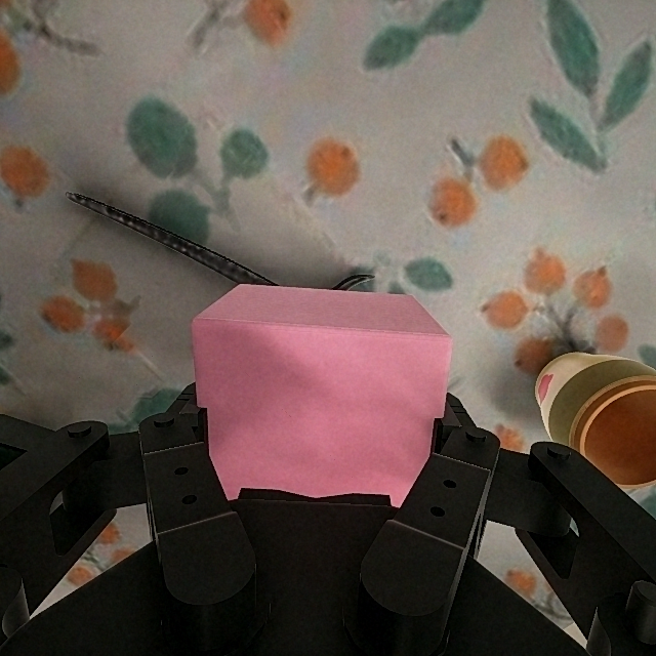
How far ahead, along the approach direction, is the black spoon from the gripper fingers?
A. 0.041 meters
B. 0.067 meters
B
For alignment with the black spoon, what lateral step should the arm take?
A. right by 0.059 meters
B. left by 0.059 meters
B
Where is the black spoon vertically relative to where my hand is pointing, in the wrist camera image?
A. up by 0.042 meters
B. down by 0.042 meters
A
